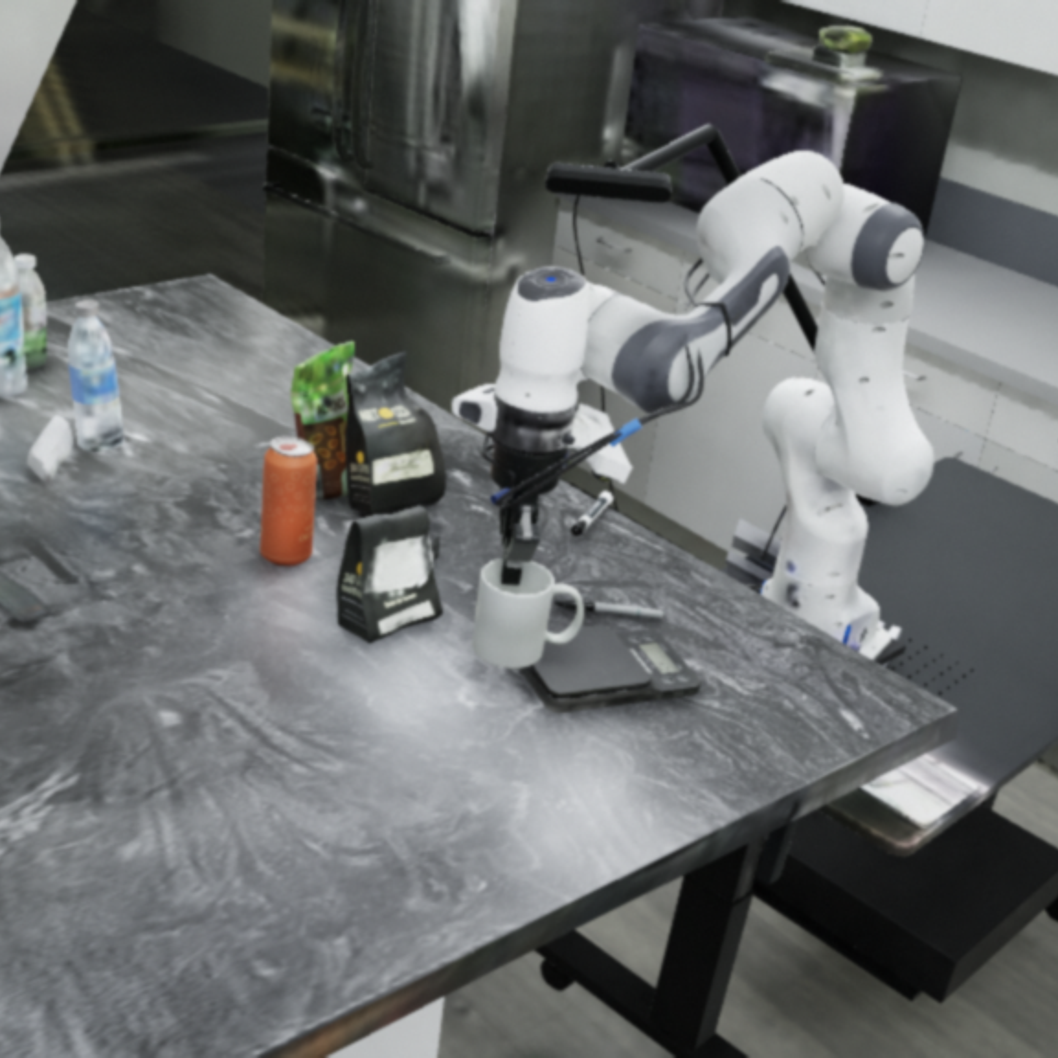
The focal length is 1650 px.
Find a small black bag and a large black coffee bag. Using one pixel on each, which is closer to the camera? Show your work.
Small black bag: at (403, 568), depth ≈ 196.3 cm
Large black coffee bag: at (381, 423), depth ≈ 220.7 cm
Compare the depths: 196.3 < 220.7
Answer: small black bag
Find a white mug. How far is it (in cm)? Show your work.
Location: (515, 638)
Opposite edges: (475, 609), (582, 622)
Size in the image = √((582 - 475)² + (622 - 609)²) = 108 px
True size ≈ 12.4 cm
Distance from the camera = focal length · true size / size in the image = 1650 · 12.4 / 108 = 189.4 cm
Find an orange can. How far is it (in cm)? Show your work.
Location: (289, 518)
Opposite edges: (285, 565), (291, 437)
Size in the image = √((291 - 285)² + (565 - 437)²) = 128 px
True size ≈ 16.3 cm
Distance from the camera = focal length · true size / size in the image = 1650 · 16.3 / 128 = 210.1 cm
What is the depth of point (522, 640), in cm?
180.6
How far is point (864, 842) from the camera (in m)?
2.92
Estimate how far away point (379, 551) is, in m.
1.93
